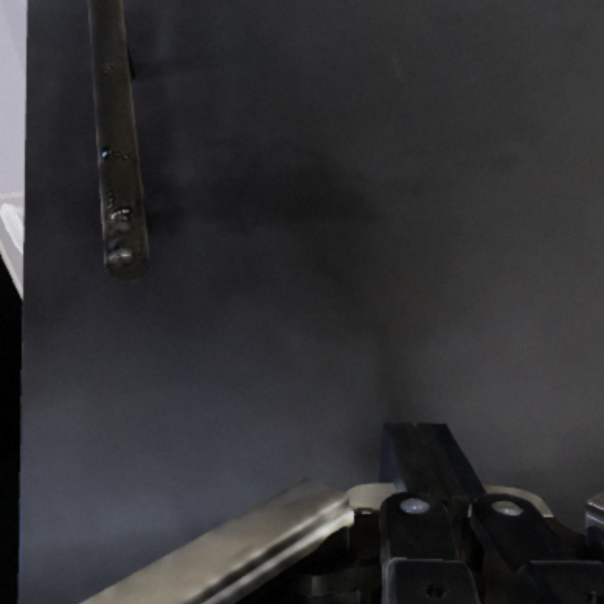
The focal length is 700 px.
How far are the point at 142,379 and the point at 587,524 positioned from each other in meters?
0.12

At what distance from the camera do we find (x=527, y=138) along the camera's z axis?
9.77 inches

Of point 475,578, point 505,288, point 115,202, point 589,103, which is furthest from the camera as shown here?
point 589,103

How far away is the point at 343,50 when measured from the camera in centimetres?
27.6

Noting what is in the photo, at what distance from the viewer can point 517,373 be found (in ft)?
0.64

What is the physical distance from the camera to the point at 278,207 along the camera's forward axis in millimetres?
231

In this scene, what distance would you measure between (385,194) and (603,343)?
0.08 meters

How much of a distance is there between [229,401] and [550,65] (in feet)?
0.57

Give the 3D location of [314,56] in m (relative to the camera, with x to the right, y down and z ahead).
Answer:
(0.004, -0.092, 0.274)

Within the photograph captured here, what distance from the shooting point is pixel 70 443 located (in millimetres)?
183

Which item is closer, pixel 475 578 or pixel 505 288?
pixel 475 578

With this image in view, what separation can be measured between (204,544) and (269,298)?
11.6 centimetres

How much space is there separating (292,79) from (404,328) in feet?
0.37

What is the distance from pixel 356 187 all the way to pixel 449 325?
59 millimetres

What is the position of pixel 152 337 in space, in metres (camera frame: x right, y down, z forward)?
(-0.044, 0.011, 0.202)

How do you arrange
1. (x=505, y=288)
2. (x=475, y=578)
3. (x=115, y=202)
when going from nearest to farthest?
(x=475, y=578) < (x=115, y=202) < (x=505, y=288)

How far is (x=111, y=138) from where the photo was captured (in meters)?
0.20

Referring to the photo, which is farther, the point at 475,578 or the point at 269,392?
the point at 269,392

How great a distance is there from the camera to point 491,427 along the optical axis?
18.7 centimetres

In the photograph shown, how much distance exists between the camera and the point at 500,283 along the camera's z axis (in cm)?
21.4

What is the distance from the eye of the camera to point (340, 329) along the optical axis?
0.20 meters

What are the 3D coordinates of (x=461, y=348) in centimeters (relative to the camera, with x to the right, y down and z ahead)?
(4.4, 1.3, 20.1)
